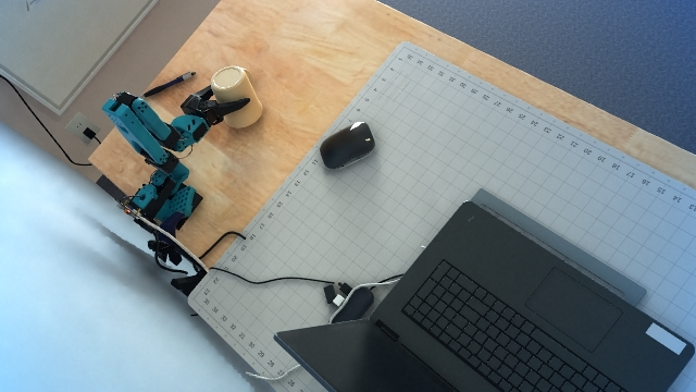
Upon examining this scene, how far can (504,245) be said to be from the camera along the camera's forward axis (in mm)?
1058

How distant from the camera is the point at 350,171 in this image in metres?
1.255

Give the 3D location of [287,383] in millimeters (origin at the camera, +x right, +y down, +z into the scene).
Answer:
(-98, 303, 1130)

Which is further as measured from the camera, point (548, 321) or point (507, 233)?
point (507, 233)

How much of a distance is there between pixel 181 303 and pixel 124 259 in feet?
0.443

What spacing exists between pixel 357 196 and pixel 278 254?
0.563 ft

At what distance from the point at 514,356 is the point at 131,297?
57.8cm

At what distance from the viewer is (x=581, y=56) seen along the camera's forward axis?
203.4 centimetres

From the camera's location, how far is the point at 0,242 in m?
0.826

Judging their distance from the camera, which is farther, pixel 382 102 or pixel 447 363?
pixel 382 102

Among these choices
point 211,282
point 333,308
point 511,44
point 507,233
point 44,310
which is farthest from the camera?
point 511,44

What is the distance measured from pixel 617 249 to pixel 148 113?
78.3cm

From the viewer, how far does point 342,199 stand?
1.237 m

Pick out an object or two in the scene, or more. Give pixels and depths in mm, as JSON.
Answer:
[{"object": "mug", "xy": [225, 89], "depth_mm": 1292}, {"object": "black computer mouse", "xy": [358, 143], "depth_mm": 1234}]

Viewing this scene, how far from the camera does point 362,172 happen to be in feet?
4.087

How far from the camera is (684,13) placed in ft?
6.491

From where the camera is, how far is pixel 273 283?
1215mm

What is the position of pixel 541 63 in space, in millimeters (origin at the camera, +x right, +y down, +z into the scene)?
(571, -391, 2068)
